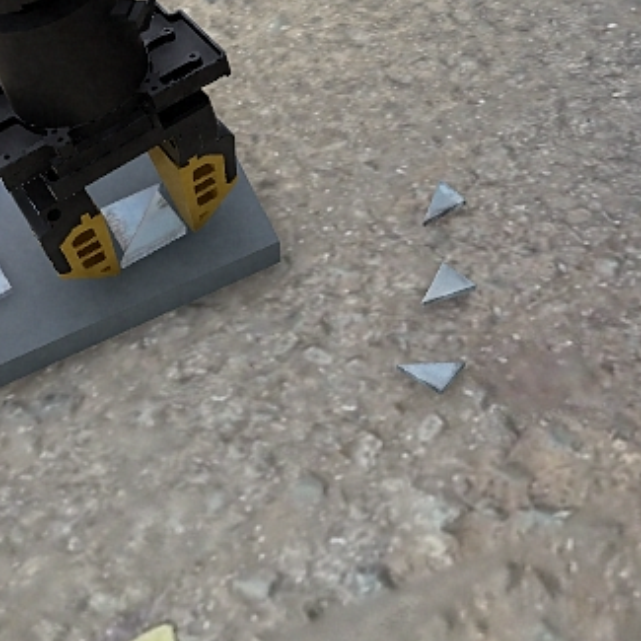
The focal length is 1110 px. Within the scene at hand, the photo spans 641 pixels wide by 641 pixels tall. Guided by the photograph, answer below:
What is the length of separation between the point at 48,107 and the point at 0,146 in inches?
1.11

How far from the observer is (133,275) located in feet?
1.596

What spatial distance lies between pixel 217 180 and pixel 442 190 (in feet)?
0.360

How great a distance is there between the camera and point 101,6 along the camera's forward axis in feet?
1.231

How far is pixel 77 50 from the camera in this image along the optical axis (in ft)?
1.238

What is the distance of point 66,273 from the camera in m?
0.454

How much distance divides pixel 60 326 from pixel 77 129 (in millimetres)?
106

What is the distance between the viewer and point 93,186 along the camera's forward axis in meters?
0.524

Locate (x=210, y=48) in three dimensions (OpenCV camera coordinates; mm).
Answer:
(-43, -106, 421)

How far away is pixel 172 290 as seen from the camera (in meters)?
0.481

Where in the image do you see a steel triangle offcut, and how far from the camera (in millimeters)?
(142, 243), 492 millimeters

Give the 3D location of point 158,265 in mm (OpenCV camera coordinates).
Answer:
(-72, -24, 488)

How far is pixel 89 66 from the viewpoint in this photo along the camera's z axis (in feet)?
1.260

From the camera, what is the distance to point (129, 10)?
38.0 centimetres
